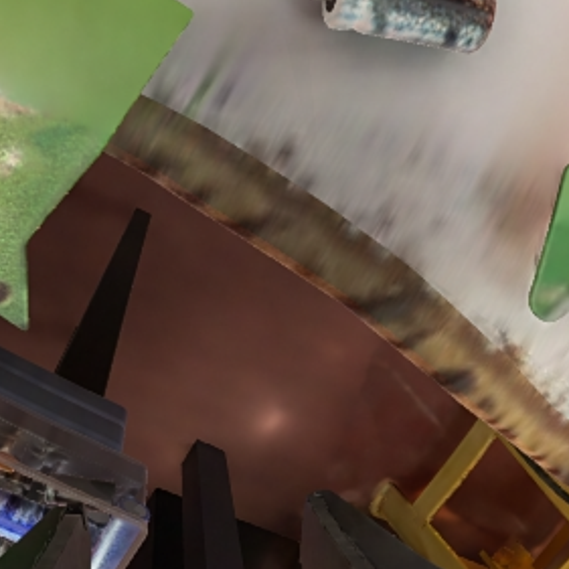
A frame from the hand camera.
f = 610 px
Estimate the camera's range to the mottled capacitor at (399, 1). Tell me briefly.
Close to 89 millimetres.
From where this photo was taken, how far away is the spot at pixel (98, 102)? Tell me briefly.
Roughly 97 millimetres.
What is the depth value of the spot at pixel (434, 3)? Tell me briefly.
I'd say 90 millimetres.
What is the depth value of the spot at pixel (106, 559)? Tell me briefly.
That's 193 millimetres.
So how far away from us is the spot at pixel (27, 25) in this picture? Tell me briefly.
The depth is 91 millimetres.
